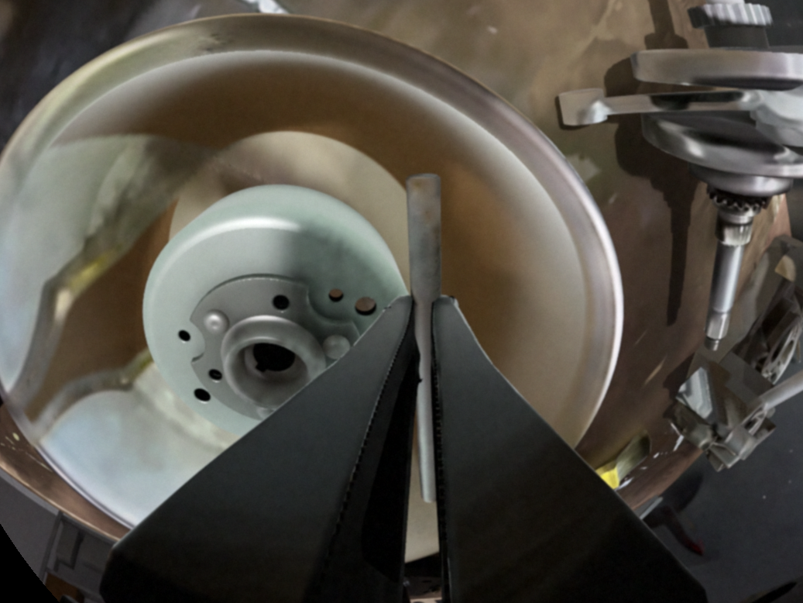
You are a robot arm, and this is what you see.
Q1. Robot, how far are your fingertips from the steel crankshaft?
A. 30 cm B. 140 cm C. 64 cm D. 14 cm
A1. D. 14 cm

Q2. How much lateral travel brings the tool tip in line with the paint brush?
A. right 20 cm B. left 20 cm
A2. A. right 20 cm

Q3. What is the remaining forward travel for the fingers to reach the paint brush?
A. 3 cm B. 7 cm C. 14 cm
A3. B. 7 cm

